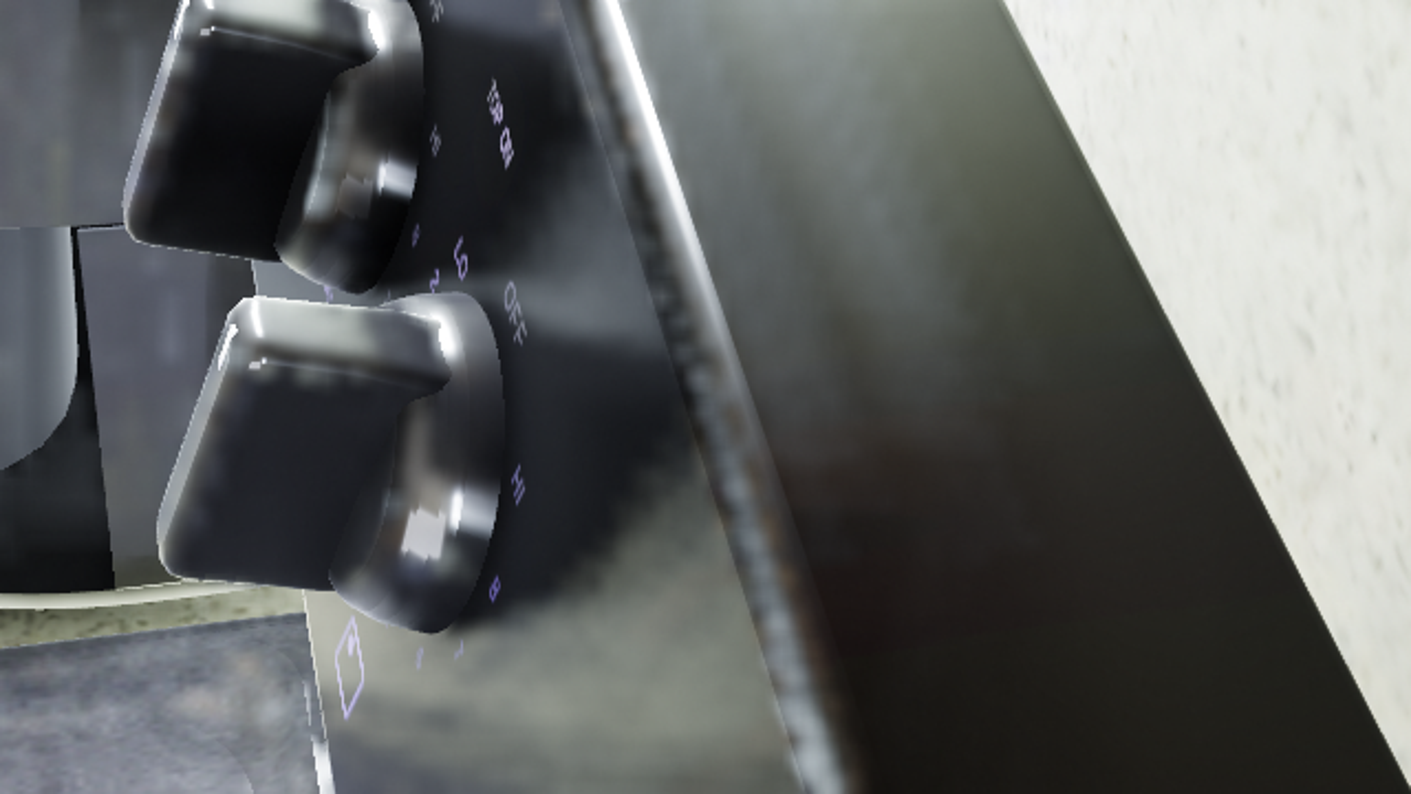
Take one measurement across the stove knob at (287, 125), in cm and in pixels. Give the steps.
Physical size: about 4.5 cm
Endpoints: (152, 93), (418, 156)
Apparent size = sqrt((418 - 152)^2 + (156 - 93)^2) = 273 px
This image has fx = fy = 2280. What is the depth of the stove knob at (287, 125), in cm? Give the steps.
Depth = focal length * physical size / apparent size = 2280 * 4.5 / 273 = 37.6 cm
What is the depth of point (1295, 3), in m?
0.404
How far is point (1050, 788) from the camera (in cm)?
23.3
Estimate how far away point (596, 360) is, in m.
0.295
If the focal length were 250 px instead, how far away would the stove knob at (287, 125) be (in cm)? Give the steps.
Depth = focal length * physical size / apparent size = 250 * 4.5 / 273 = 4.1 cm
